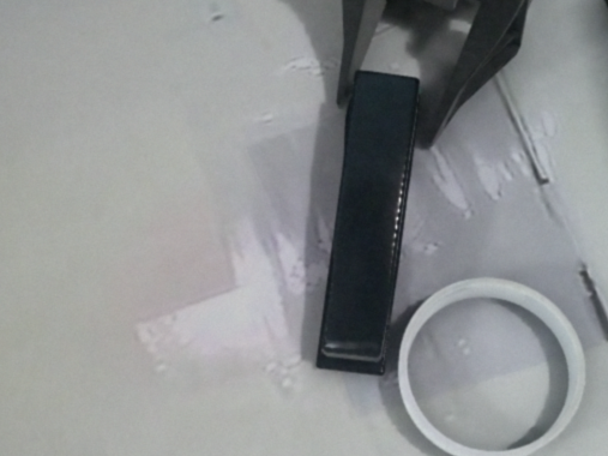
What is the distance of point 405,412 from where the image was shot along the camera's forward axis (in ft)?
1.90

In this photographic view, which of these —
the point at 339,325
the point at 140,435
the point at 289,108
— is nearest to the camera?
the point at 339,325

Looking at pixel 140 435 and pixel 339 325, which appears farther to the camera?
pixel 140 435

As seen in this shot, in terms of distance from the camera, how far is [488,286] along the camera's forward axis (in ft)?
1.84

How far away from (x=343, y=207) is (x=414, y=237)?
0.07 meters

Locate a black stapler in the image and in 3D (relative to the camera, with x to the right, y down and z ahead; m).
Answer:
[389,95], at (0.045, -0.070, 0.562)

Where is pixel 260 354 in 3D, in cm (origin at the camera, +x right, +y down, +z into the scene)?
(-2.4, 7.0, 59.3)

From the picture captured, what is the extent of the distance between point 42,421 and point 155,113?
188 mm

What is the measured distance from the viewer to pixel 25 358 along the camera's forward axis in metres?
0.60

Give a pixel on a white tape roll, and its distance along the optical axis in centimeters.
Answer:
[567, 337], 55.4 centimeters

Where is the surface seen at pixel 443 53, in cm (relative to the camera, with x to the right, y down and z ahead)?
(8.3, -10.4, 63.2)

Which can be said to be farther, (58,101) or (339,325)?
(58,101)

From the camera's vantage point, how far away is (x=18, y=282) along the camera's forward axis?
24.18 inches

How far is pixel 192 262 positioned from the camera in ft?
2.00

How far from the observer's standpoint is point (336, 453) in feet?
1.89

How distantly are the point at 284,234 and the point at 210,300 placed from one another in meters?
0.06

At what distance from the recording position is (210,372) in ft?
1.94

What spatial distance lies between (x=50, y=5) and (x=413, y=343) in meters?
0.30

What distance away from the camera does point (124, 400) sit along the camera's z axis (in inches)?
23.31
